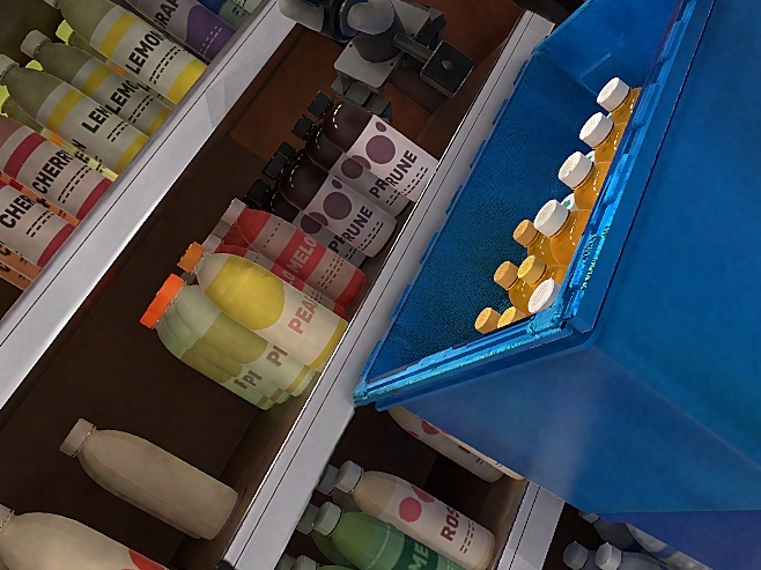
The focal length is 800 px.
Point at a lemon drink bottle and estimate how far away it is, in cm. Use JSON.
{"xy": [124, 125], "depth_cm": 100.1}
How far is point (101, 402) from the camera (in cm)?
110.6
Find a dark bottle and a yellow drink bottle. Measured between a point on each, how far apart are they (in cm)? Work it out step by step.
Dark bottle: at (392, 147), depth ~ 104.5 cm
Yellow drink bottle: at (287, 325), depth ~ 92.6 cm
Gap in the image plane ~ 24.7 cm
Depth gap = 104.5 - 92.6 = 11.9 cm
Total distance = sqrt(gap in the image plane**2 + depth gap**2) = sqrt(24.7**2 + 11.9**2) = 27.4 cm
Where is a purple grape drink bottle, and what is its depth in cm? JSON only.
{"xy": [207, 34], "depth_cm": 107.3}
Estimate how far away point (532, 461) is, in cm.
86.5
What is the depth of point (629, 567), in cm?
102.5
